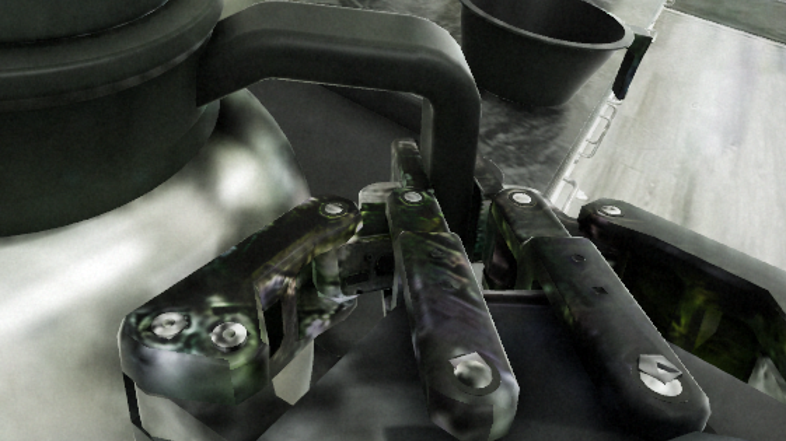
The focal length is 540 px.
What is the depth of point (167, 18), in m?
0.111
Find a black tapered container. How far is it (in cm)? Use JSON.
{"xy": [520, 32], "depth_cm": 49.0}
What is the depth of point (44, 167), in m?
0.100
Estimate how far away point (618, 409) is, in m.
0.072
